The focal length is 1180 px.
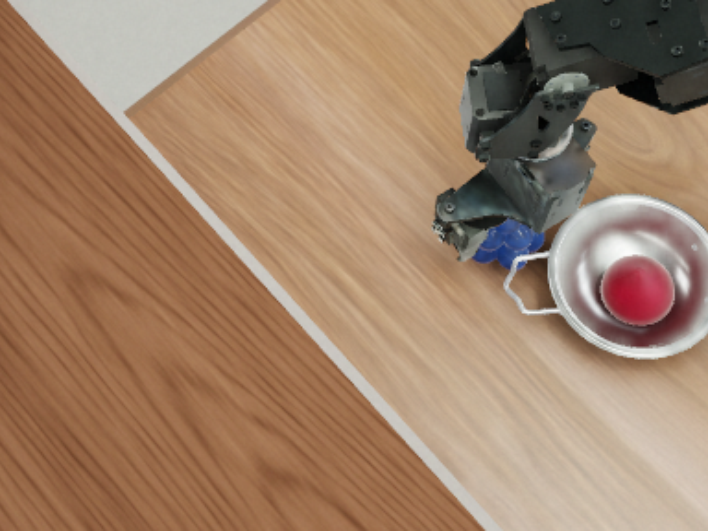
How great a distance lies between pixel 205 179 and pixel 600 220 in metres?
0.24

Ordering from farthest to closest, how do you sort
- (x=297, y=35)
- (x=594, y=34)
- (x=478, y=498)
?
(x=297, y=35) → (x=478, y=498) → (x=594, y=34)

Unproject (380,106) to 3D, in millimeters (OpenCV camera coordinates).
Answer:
(17, -100, 744)

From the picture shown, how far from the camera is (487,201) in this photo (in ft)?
2.02

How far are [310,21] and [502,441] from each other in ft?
0.98

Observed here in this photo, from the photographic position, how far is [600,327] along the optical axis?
2.235ft

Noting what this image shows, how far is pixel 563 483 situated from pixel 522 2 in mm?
316

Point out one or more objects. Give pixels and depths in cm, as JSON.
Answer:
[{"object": "silver container", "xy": [605, 225], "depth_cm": 69.7}]

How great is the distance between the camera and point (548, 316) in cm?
68.9

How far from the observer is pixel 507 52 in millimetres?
559

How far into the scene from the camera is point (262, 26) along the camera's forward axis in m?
0.77

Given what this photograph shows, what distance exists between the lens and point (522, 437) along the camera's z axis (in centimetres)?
66.1

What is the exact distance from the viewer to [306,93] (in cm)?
74.7

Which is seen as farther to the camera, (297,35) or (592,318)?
(297,35)

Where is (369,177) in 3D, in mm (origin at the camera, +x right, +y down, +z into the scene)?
(10, -54, 724)

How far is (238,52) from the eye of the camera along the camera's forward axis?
759mm

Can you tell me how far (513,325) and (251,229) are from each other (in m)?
0.17

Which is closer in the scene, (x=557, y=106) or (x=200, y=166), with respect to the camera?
(x=557, y=106)
